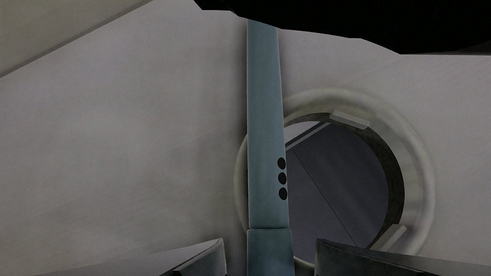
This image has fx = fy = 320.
(1) What horizontal-and-vertical displacement aligns the gripper with the beige cable hole grommet at pixel (400, 236)? Measure in cm. Don't use digits.
Solution: four centimetres to the right / zero centimetres up
(2) What distance is the beige cable hole grommet at pixel (400, 236) from the camera at? Measure in cm. Don't use digits.
Solution: eleven centimetres
(3) fingertips to point (311, 117), forward component along the approach axis only? Measure in cm. Don't use digits.
Solution: four centimetres
(4) Along the gripper frame's vertical axis, how far is point (311, 117) from where the gripper points? Measure in cm. Don't use digits.
Solution: four centimetres up
(5) Within 4 centimetres, is the end effector aimed at point (252, 96)?
Solution: no
(6) Left/right offset of point (311, 117) with respect to the end effector? Measure in cm. Don't use digits.
Solution: two centimetres to the right
(7) Estimate the distance from the fingertips to point (259, 132). Measure in cm. Don't use digits.
Solution: four centimetres
(8) How far from the camera would you say point (252, 96) is? Measure in cm. Don't use digits.
Solution: eleven centimetres
